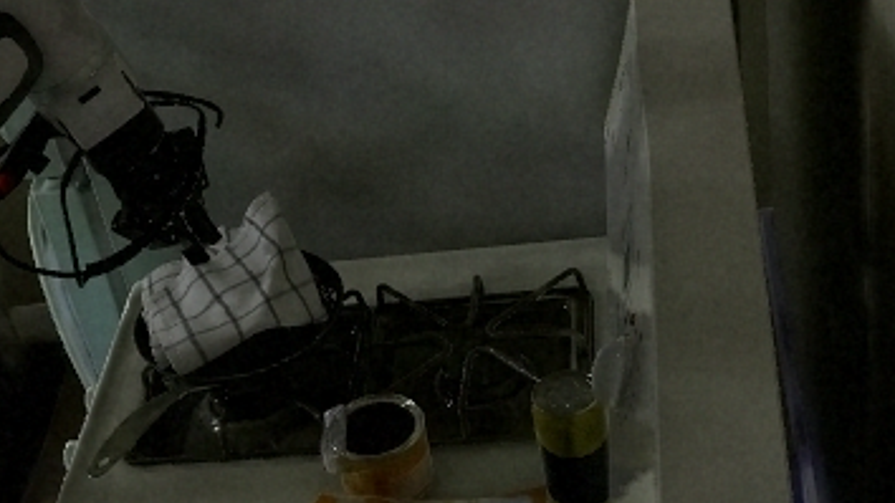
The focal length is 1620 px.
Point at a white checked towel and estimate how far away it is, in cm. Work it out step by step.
Position in the image: (271, 291)
Edges: (141, 315), (302, 252)
Apparent size = sqrt((302 - 141)^2 + (315 - 252)^2) = 173 px
Real size: about 16.7 cm
Distance from the camera = focal length * real size / apparent size = 1620 * 16.7 / 173 = 156.4 cm
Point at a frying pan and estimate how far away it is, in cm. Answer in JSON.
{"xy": [249, 382], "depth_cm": 148.8}
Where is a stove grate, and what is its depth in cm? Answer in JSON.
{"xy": [587, 312], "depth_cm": 156.3}
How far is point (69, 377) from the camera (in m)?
3.227
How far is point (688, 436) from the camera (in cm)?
101.1
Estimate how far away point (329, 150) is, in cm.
165.2
